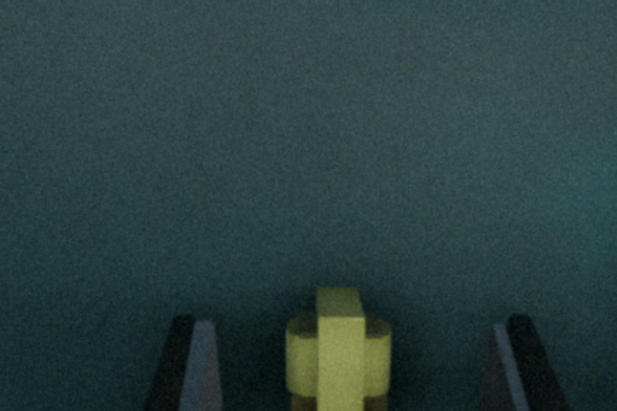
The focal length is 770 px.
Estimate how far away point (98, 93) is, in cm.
14.6
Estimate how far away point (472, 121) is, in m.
0.15
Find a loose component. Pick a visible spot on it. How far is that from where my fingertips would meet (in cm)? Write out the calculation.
Where the fingertips would meet: at (350, 363), depth ~ 13.9 cm
Loose component: at (326, 371), depth ~ 13.1 cm
Ahead = object depth - fingertip depth = 13.1 - 13.9 = -0.8 cm
Right of the fingertips ~ -0.4 cm
Down from the fingertips ~ 0.1 cm
Straight-line distance = sqrt(ahead**2 + right**2 + down**2) = sqrt((-0.8)**2 + (-0.4)**2 + 0.1**2) = 0.9 cm
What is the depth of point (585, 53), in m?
0.15
